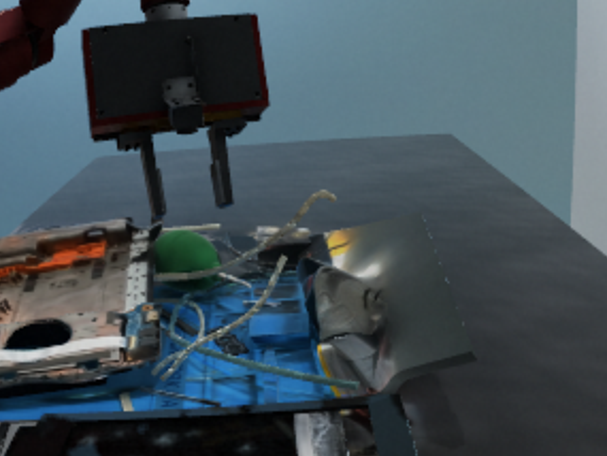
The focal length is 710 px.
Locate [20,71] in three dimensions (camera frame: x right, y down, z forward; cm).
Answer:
(-32.1, -17.2, 74.0)

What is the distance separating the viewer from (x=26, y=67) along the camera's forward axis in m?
0.74

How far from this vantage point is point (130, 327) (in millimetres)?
519

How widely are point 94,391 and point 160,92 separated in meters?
0.24

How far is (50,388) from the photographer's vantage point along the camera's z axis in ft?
1.59

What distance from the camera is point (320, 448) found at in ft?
1.26

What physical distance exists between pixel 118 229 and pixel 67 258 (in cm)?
5.8

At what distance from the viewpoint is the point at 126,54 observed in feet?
1.81

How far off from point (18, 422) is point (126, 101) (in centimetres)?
25.9

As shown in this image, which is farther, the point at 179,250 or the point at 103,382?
the point at 179,250

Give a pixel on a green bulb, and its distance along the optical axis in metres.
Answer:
(190, 243), 0.630 metres

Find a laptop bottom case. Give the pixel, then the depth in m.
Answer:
(105, 280), 0.615 m

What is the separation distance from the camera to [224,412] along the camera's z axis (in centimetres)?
41.8

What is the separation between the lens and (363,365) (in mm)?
459

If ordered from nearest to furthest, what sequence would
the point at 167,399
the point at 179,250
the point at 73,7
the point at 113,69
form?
the point at 167,399, the point at 113,69, the point at 179,250, the point at 73,7

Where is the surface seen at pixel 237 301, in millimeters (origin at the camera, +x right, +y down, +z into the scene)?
(-60, 65, 630)

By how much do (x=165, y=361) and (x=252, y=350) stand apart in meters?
0.07

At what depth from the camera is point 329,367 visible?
46.4 centimetres

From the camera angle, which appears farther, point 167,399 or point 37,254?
point 37,254
